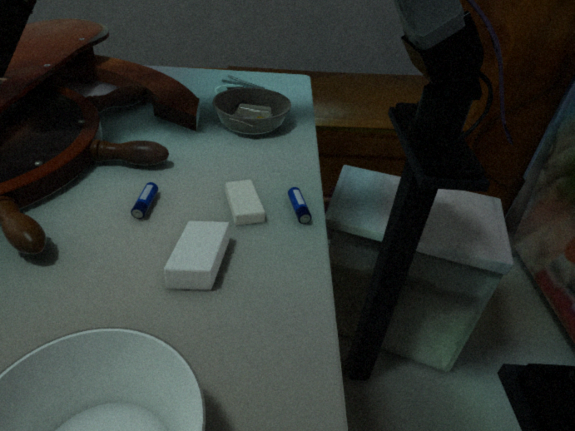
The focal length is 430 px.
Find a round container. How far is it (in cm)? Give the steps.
Pixel: (265, 96)
Opposite edges: (216, 111), (288, 111)
Apparent span = 288 - 216 = 72 px
Physical span ≈ 9.8 cm
Depth = focal length * physical span / apparent span = 430 * 9.8 / 72 = 58.5 cm
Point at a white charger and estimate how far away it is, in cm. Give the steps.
Pixel: (182, 270)
Opposite edges: (175, 247), (221, 263)
Apparent span = sqrt((221 - 175)^2 + (263 - 247)^2) = 49 px
Physical span ≈ 4.4 cm
Depth = focal length * physical span / apparent span = 430 * 4.4 / 49 = 38.6 cm
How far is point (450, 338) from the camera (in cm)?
88.5
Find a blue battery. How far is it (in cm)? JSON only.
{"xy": [299, 212], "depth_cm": 44.0}
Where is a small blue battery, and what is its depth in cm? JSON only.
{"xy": [138, 210], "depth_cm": 43.3}
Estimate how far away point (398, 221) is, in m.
0.659
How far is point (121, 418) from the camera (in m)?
0.275
